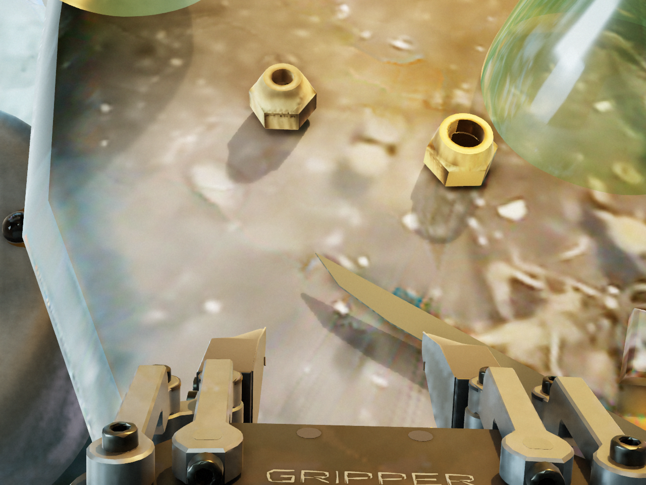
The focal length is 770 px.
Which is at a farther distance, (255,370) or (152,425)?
(255,370)

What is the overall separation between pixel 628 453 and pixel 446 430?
0.114 ft

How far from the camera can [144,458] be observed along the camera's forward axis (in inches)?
4.45

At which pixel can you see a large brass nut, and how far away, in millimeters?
[464, 162], 295 millimeters

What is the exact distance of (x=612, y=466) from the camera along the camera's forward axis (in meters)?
0.114

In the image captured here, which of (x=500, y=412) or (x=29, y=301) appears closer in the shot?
(x=500, y=412)

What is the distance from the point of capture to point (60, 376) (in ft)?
2.736

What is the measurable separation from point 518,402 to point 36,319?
0.778 meters

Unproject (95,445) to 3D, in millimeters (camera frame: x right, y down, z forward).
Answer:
(-34, 31, 115)

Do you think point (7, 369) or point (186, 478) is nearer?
point (186, 478)

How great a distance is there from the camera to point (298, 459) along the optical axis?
12.7cm

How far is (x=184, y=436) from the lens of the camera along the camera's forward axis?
0.392ft

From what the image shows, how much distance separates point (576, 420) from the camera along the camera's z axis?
0.135m

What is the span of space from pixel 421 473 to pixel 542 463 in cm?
1.9

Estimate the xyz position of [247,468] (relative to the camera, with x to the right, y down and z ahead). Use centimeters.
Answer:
(-1.2, 3.6, 12.3)

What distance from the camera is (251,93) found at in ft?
1.030

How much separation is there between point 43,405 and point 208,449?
0.769 m

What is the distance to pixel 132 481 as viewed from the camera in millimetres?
112
